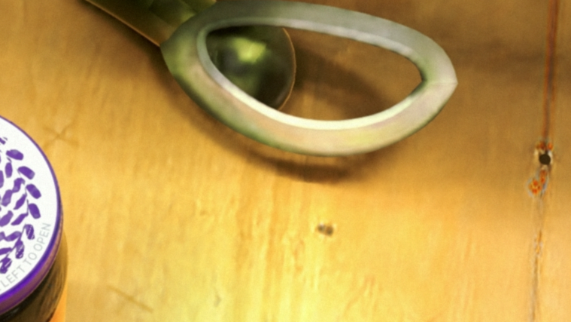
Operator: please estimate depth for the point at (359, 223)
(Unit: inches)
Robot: 29.0 inches
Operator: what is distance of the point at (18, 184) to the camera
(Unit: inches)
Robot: 22.9 inches
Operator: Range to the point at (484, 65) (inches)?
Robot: 30.4 inches
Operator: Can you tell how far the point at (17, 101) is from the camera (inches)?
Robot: 29.2 inches
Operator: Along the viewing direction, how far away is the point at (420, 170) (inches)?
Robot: 29.5 inches
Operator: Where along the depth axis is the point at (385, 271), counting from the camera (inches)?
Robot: 28.7 inches
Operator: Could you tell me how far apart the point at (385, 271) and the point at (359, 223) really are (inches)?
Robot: 0.8 inches
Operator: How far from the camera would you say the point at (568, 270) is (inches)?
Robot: 29.1 inches
